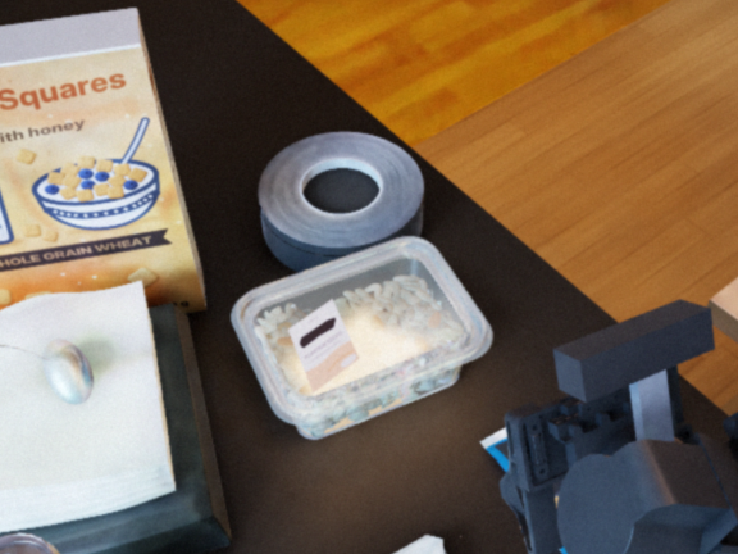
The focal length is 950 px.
depth of the point at (483, 195)
1.98 m
depth of the point at (374, 539)
0.70 m
depth of the point at (578, 90)
2.19 m
